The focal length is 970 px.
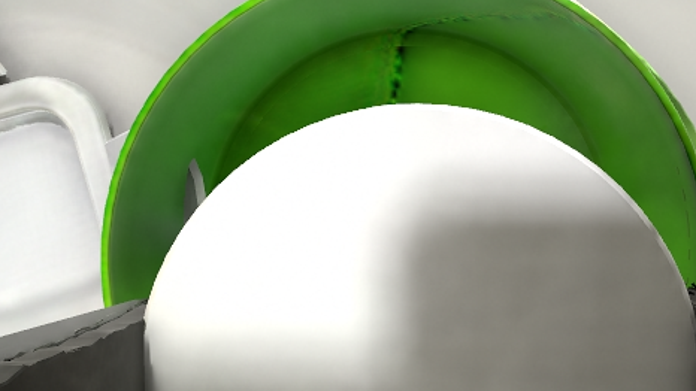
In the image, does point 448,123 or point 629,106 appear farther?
point 629,106

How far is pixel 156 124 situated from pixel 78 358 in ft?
0.333

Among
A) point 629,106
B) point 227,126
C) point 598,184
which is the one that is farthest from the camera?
point 227,126

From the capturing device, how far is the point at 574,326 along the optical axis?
81mm

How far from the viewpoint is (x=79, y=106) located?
0.201 m

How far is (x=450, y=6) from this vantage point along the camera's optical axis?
181mm

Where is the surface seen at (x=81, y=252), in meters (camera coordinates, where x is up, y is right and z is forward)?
(-0.012, -0.056, 0.209)

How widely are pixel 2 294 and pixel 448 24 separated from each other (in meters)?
0.109

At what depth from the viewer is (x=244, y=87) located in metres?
0.192

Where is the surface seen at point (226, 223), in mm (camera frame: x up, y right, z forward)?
(-2, -10, 83)

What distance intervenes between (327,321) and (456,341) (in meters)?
0.011

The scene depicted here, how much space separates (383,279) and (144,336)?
21mm

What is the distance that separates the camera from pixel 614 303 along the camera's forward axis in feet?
0.265

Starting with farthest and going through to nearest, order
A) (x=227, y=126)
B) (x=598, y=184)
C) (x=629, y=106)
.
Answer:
(x=227, y=126)
(x=629, y=106)
(x=598, y=184)

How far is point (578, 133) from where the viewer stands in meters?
0.199

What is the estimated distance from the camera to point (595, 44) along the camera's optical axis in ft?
0.532

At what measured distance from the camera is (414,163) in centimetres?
8.1

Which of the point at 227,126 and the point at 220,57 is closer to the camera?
the point at 220,57

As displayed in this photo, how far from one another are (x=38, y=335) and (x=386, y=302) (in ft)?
0.091

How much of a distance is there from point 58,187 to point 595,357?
0.151m

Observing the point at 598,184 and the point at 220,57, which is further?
the point at 220,57

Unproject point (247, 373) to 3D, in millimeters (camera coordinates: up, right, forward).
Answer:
(-15, -9, 84)

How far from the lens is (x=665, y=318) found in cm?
8.0
